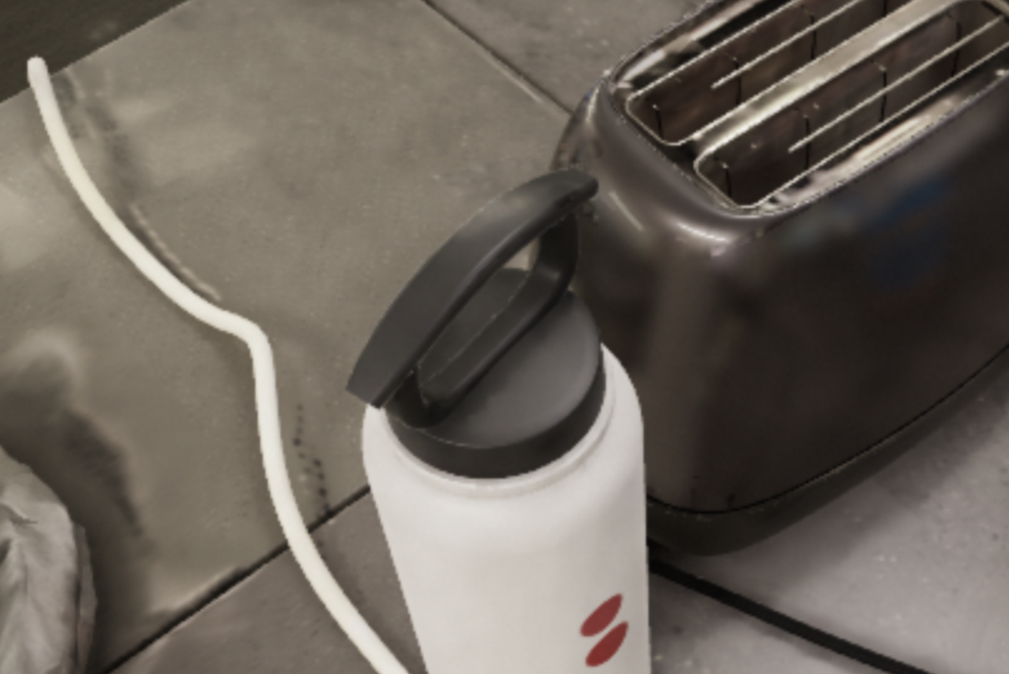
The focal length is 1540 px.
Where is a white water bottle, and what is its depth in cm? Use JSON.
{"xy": [466, 552], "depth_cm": 47.3}
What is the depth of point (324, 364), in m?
0.76
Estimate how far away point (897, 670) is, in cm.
63.8
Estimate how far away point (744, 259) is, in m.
0.56
